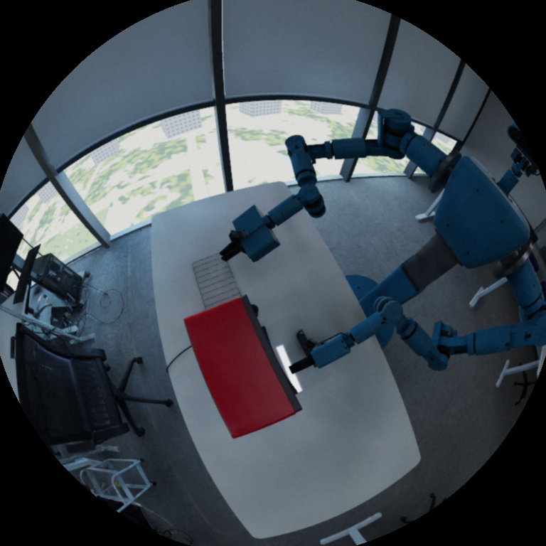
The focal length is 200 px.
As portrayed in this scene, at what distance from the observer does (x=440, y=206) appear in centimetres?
40.1

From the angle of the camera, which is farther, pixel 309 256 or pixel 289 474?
pixel 309 256

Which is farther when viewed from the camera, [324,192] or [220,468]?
[324,192]

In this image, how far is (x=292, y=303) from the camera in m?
0.711

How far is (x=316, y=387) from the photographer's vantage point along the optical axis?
0.573m

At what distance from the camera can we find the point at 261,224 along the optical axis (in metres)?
0.511

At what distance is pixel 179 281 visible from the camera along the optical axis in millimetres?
726

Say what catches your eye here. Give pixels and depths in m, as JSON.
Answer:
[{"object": "toaster oven", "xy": [239, 394], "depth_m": 0.387}]

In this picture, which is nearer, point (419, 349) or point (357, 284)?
point (419, 349)

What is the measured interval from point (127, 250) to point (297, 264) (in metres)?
1.798

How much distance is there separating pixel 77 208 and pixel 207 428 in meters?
1.981

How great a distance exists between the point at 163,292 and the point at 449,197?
40.37 inches

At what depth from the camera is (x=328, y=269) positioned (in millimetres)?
784

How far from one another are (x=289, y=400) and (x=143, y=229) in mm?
2111

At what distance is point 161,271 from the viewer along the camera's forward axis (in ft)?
2.435

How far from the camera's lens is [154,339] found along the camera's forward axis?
126.5 cm

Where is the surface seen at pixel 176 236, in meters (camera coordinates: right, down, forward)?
(-0.448, -0.170, 0.828)

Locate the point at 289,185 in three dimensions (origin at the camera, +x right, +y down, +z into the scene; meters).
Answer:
(0.190, -0.999, 2.081)
